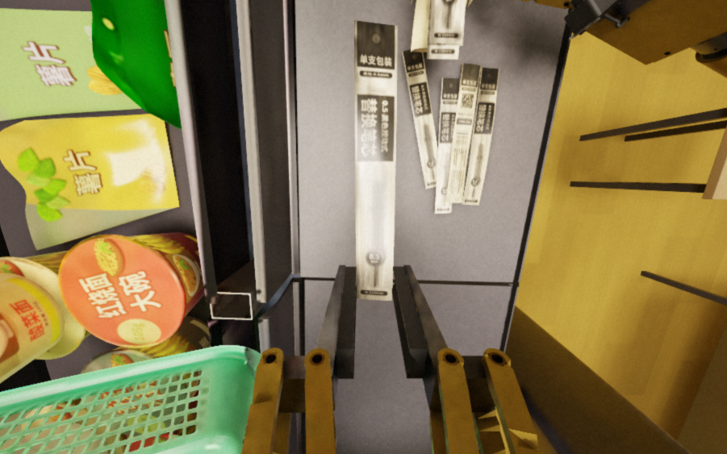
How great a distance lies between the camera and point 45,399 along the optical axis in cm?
22.5

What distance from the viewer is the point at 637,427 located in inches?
12.94

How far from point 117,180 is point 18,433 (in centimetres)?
27.1

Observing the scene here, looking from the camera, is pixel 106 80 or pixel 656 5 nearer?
pixel 656 5

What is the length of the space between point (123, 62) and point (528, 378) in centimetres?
73.9

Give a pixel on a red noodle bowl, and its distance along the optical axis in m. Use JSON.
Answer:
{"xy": [116, 287], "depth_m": 0.277}

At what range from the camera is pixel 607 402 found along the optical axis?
0.368 meters

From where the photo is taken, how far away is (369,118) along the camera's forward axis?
5.98 inches

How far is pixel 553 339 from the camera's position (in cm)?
50.7

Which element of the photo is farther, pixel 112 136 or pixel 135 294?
pixel 112 136

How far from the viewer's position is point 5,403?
0.711 ft

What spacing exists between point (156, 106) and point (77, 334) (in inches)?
11.88

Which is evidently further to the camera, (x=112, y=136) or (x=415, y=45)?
(x=112, y=136)

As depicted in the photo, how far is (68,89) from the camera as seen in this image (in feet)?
1.027

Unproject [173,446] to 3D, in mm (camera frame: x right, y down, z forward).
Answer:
(-169, 196, 206)

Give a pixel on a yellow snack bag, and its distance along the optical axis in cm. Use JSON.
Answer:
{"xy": [127, 172], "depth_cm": 32.5}

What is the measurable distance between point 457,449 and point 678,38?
35.4 cm

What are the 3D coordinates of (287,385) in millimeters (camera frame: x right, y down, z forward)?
(-30, 62, 92)

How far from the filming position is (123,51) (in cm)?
24.8
